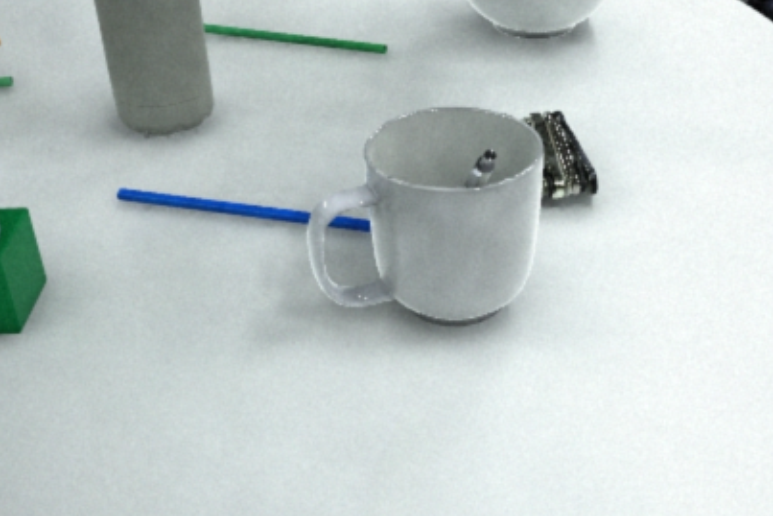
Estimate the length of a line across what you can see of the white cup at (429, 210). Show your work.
Physical span ≈ 10.5 cm
Endpoints: (335, 191), (536, 232)
Apparent span = sqrt((536 - 335)^2 + (232 - 191)^2) = 205 px
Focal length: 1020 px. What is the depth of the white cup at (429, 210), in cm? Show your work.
Depth = focal length * physical span / apparent span = 1020 * 10.5 / 205 = 52.2 cm
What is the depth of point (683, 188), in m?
0.674
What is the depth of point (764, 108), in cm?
77.6
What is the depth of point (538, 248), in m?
0.614
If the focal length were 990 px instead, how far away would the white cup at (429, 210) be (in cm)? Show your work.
Depth = focal length * physical span / apparent span = 990 * 10.5 / 205 = 50.7 cm
